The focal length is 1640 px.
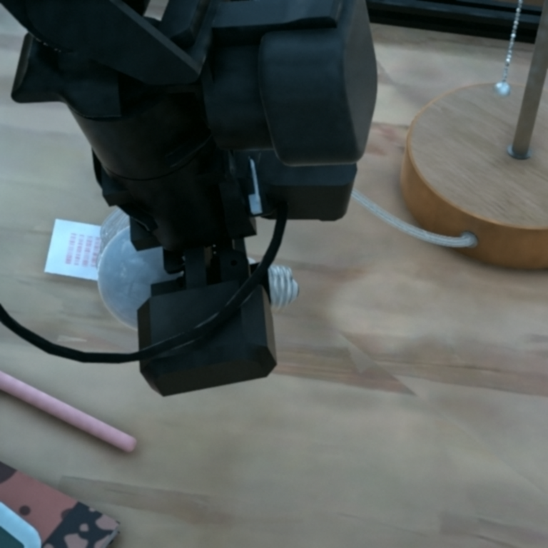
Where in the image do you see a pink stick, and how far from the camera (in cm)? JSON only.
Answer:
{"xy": [8, 385], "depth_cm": 88.1}

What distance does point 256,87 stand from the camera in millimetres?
681

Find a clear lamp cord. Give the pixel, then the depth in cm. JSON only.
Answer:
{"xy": [435, 237], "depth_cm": 95.4}

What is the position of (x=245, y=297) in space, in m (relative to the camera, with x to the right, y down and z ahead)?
(-0.013, 0.011, 0.752)

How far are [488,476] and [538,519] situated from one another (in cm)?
3.6

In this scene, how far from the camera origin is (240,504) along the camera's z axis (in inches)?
33.24

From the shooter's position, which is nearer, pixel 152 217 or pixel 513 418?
pixel 152 217

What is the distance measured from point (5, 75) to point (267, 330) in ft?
1.307

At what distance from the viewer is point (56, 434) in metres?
0.869

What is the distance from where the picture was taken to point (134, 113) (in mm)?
696

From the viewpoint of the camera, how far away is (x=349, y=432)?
88.4 cm

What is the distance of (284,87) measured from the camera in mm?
669

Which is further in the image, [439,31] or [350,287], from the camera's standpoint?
[439,31]

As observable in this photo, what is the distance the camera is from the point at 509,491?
86.2 cm

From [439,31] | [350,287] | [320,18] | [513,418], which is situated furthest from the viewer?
[439,31]

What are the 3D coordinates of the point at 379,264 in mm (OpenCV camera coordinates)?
(63, -6, 979)

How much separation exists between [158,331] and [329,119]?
5.73 inches

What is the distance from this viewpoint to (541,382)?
91.9 cm

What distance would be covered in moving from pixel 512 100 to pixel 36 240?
1.033ft
